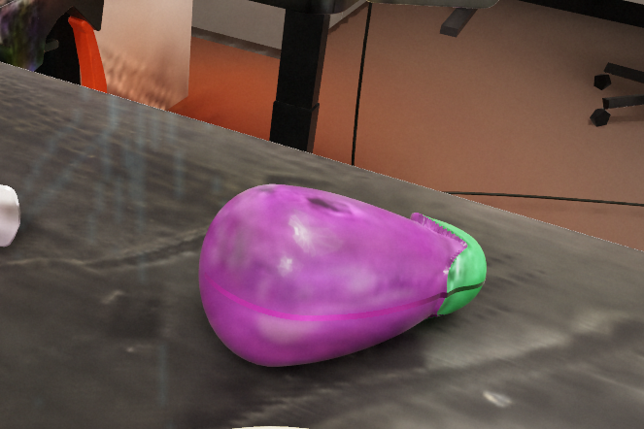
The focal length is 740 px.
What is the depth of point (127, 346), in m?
0.17
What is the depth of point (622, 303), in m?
0.21
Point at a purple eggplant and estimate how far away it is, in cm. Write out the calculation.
Position in the image: (321, 303)
Endpoints: (327, 359), (354, 199)
Size in pixels = sqrt((354 - 327)^2 + (359 - 199)^2) = 162 px
Actual size: about 3.6 cm
Distance = focal length * actual size / size in pixels = 740 * 3.6 / 162 = 16.4 cm
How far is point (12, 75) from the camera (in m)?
0.30
